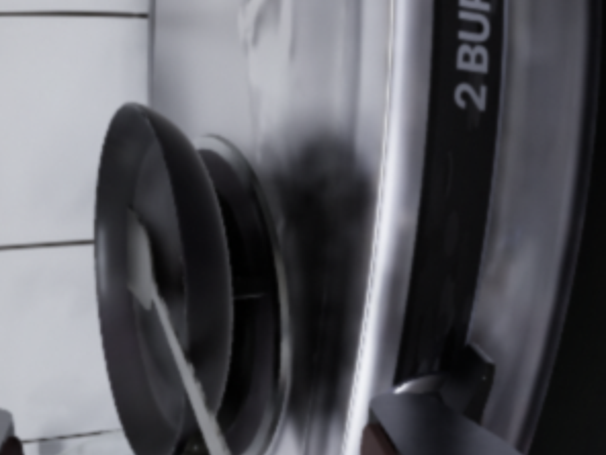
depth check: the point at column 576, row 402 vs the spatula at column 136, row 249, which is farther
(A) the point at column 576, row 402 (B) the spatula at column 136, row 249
(B) the spatula at column 136, row 249
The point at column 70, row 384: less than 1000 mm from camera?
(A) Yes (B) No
(A) Yes
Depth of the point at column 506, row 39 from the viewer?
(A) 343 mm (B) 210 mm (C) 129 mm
(B) 210 mm
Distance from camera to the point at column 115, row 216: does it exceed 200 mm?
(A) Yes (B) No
(A) Yes
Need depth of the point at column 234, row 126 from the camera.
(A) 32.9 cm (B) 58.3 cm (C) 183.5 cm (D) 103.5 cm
(A) 32.9 cm
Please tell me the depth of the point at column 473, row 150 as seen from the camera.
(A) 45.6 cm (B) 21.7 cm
(B) 21.7 cm
